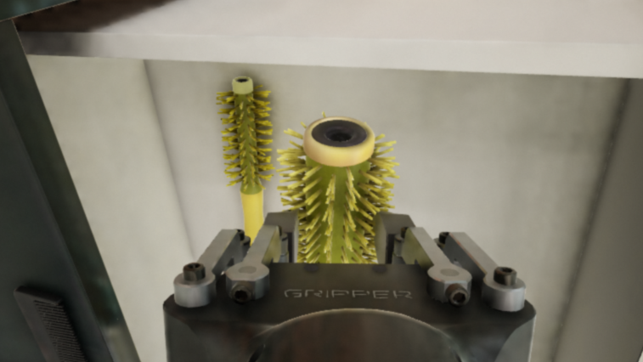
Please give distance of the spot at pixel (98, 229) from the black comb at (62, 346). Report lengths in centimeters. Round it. Roughly 10 cm.
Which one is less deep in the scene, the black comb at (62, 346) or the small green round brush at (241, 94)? The black comb is nearer the lens.
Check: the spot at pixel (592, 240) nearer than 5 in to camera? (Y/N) N.
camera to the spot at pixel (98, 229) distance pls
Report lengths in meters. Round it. The spot at pixel (98, 229) sits about 0.33 m away.
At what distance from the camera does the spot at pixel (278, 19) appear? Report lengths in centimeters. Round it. Somewhere near 22 cm.
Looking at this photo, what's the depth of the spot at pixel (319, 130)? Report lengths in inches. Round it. Close to 8 in.
